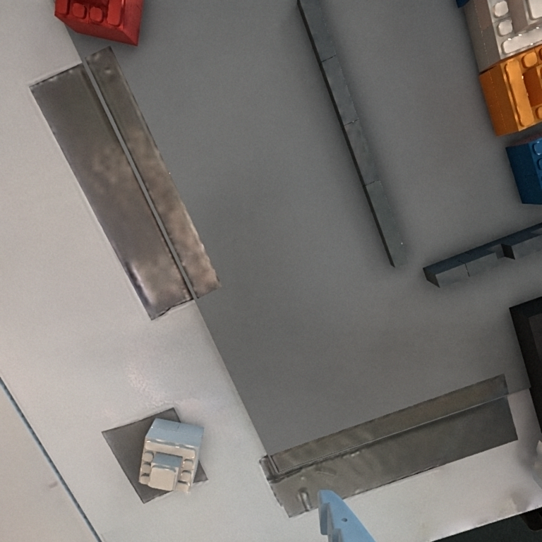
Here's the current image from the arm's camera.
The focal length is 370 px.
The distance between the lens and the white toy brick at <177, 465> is 215 mm.
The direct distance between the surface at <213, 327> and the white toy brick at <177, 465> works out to 81 mm.
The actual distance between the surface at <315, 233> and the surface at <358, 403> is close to 109 mm.
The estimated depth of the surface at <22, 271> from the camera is 222 mm.
